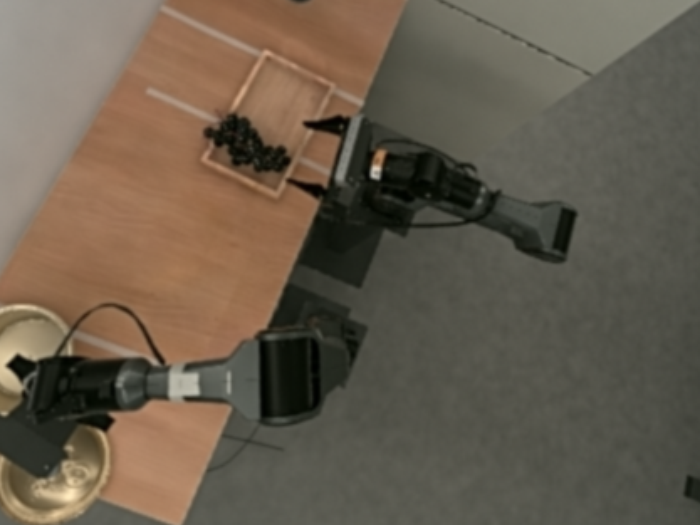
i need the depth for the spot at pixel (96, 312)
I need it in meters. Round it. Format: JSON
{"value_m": 0.95}
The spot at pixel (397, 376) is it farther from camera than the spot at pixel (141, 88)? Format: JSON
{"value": true}
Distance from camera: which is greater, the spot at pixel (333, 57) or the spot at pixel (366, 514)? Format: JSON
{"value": "spot at pixel (366, 514)"}
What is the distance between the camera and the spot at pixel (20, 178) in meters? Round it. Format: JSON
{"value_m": 0.84}
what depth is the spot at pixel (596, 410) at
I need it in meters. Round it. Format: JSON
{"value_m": 1.87}
